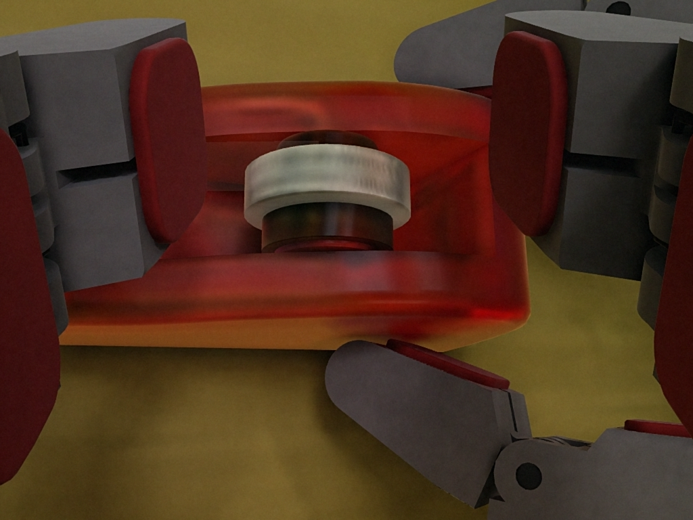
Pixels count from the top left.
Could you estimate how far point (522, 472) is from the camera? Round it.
approx. 17 cm
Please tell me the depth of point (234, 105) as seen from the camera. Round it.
approx. 17 cm
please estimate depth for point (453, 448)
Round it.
approx. 18 cm
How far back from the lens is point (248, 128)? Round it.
approx. 17 cm
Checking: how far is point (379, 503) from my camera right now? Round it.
approx. 22 cm
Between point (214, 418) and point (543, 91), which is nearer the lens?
point (543, 91)
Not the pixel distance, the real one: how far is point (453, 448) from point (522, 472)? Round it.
approx. 2 cm
